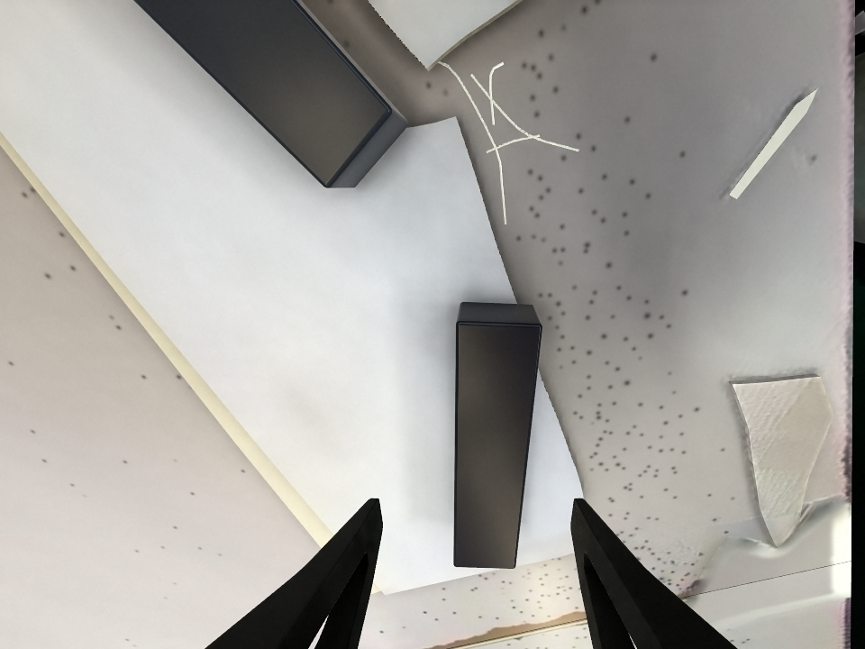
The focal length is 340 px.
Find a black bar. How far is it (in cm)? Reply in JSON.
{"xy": [491, 411], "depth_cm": 14.9}
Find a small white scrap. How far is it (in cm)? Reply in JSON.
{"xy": [787, 452], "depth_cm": 19.1}
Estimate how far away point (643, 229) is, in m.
0.15
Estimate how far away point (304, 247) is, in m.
0.15
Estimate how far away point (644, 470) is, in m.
0.20
